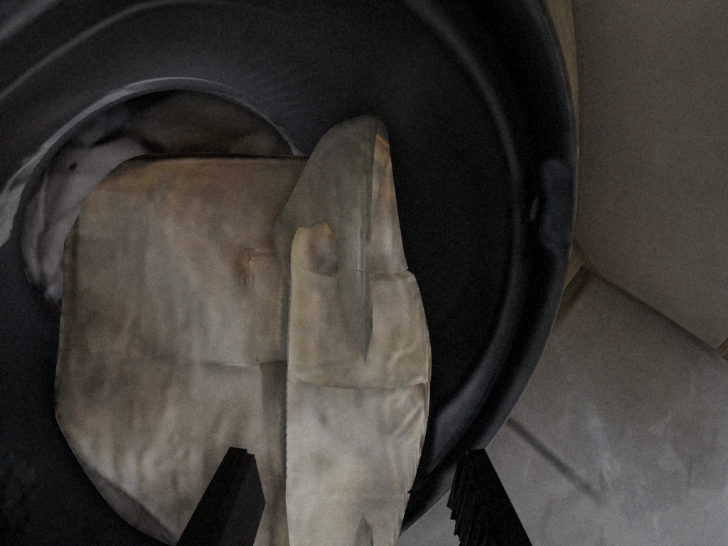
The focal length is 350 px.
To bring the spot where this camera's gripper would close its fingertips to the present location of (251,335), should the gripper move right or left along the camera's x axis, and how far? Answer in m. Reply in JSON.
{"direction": "left", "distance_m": 0.048}

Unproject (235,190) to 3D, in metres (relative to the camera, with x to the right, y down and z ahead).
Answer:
(-0.056, -0.036, 0.143)

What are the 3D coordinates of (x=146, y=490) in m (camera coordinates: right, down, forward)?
(-0.099, 0.099, 0.116)

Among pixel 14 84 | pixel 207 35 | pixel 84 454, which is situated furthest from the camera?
pixel 84 454

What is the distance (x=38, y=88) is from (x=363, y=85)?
4.35 inches

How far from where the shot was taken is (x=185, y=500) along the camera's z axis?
122mm

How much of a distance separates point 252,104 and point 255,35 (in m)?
0.087

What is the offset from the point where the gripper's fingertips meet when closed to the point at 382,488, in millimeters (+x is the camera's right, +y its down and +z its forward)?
(10, 10, 13)

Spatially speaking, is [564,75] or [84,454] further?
[84,454]

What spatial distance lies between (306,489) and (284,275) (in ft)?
0.292

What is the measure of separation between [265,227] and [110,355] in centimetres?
10.0

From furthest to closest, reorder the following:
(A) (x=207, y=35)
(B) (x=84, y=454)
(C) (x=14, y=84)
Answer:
(B) (x=84, y=454), (A) (x=207, y=35), (C) (x=14, y=84)

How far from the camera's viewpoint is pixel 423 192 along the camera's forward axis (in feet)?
0.457

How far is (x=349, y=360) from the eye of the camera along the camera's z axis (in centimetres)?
12.6

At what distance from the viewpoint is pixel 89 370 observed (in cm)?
12.9

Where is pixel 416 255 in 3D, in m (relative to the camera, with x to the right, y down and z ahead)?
(0.025, -0.008, 0.163)

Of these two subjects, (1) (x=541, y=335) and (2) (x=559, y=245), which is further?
(1) (x=541, y=335)

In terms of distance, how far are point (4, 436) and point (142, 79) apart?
0.162 meters

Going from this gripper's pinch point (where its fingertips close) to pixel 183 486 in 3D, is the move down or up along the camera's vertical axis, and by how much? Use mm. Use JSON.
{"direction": "down", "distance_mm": 22}

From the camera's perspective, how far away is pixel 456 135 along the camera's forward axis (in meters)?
0.100

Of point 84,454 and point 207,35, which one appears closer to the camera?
point 207,35

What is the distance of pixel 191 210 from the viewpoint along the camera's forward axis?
0.142m

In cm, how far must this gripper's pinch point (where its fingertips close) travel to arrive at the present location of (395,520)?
3.3

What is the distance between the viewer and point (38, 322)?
0.139m

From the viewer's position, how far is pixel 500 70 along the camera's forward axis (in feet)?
0.236

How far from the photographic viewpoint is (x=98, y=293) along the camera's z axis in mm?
138

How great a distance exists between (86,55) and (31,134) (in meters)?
0.045
